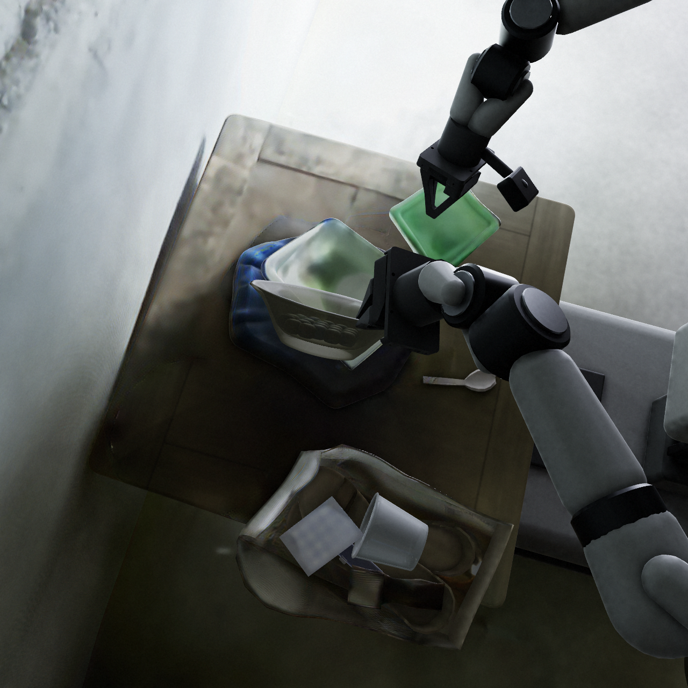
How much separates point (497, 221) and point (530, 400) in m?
0.550

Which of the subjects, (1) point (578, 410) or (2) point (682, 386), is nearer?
(1) point (578, 410)

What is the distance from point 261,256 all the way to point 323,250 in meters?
0.094

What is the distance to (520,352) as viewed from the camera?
1.782 feet

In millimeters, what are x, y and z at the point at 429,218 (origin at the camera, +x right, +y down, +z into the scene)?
(126, -185, 1025)

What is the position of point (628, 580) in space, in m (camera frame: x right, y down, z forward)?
(0.184, 0.153, 0.449)

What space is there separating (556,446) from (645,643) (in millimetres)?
137

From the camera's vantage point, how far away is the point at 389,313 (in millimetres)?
686

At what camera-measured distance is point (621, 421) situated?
4.120ft

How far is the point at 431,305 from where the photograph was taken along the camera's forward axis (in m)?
0.657

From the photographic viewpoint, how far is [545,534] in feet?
3.900

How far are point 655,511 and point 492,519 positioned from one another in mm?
452

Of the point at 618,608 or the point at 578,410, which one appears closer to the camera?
the point at 618,608

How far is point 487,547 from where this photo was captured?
0.950 metres

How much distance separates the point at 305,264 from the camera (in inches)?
41.04

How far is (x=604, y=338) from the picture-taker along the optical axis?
4.276 ft

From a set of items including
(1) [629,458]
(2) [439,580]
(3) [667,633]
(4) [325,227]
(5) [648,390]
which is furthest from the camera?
(5) [648,390]
